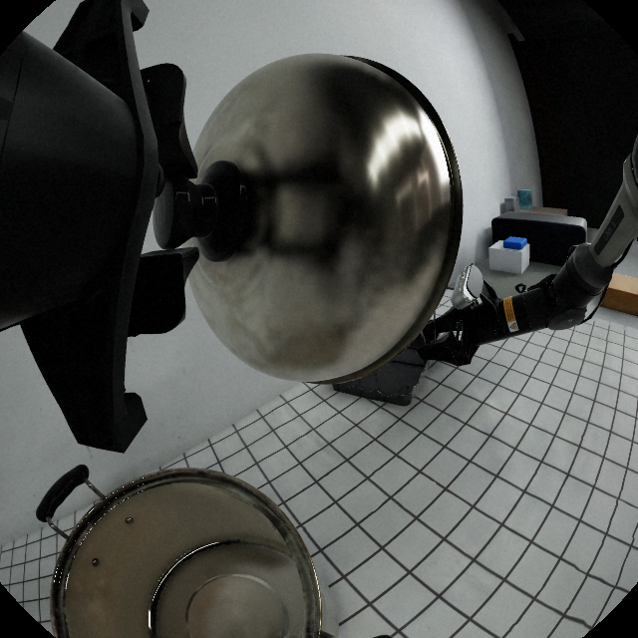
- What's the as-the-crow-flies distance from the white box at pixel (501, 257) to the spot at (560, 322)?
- 531 millimetres
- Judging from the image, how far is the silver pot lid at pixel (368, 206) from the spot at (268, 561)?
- 319 millimetres
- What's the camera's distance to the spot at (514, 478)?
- 229 millimetres
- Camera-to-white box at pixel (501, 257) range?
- 713 millimetres
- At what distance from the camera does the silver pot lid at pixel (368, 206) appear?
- 92 millimetres
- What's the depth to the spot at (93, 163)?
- 31 millimetres
